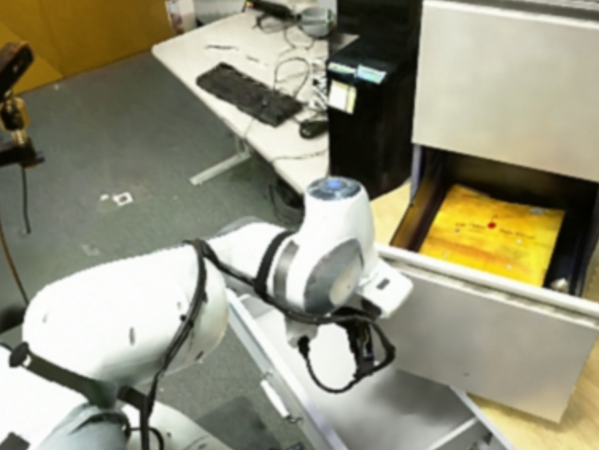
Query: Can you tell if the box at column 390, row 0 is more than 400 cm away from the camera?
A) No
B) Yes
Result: A
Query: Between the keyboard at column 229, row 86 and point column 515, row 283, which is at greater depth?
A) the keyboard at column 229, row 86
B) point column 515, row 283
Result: A
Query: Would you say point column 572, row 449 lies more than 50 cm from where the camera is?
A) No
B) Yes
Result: B
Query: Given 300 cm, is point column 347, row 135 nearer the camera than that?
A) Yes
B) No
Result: A
